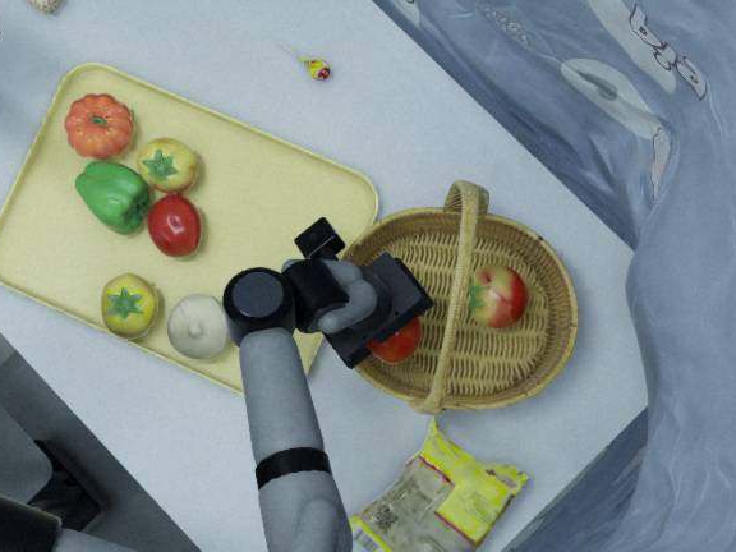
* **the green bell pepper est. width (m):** 0.09
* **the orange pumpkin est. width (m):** 0.08
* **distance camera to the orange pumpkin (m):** 1.41
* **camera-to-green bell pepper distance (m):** 1.39
